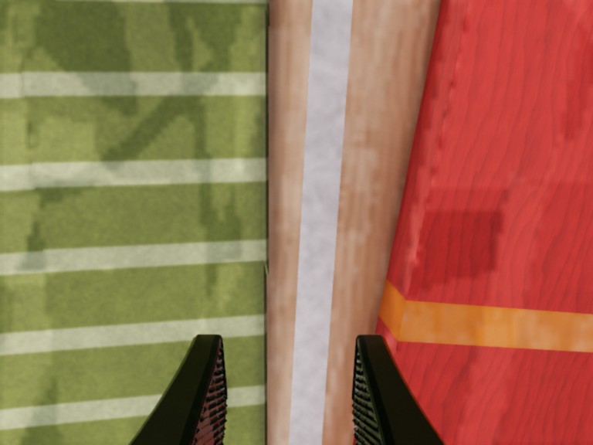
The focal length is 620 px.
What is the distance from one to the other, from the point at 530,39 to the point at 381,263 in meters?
0.084

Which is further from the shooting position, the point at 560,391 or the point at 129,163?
the point at 560,391

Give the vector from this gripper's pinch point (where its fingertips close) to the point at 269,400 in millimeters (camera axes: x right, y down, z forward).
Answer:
(-8, 30, 72)

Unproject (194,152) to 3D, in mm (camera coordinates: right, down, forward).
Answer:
(-31, -21, 185)

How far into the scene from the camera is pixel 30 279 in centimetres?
18.6

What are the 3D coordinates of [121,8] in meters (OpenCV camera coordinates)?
(-0.048, -0.059, 0.171)

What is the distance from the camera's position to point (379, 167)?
202 mm

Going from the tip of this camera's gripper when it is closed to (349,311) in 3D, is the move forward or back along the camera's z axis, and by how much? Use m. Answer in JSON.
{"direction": "forward", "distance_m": 0.068}

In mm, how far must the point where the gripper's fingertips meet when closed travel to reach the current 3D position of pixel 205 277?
59

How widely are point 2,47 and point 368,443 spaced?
13.8 centimetres

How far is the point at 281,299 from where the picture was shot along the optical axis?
0.685ft

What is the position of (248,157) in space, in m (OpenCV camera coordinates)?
(-0.015, -0.020, 0.188)

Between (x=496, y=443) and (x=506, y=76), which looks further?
(x=496, y=443)

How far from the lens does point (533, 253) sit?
0.198 m

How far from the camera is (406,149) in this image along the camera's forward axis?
0.664 feet

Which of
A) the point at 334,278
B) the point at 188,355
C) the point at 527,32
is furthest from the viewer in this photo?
the point at 334,278

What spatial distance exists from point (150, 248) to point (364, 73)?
0.281 feet

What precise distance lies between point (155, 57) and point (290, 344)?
0.341 ft

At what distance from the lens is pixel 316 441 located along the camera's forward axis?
22.6cm

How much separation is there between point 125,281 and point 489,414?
0.426ft

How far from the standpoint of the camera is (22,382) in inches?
7.66

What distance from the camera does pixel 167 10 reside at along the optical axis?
0.567ft

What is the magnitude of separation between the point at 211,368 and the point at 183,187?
7.3cm

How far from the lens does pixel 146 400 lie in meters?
0.204

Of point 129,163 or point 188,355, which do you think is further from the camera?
point 129,163

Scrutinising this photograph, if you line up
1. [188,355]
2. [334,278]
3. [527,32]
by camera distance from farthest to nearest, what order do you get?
[334,278] → [527,32] → [188,355]

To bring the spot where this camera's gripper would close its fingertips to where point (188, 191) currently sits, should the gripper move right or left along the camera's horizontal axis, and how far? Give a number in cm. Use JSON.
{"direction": "left", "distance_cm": 3.1}
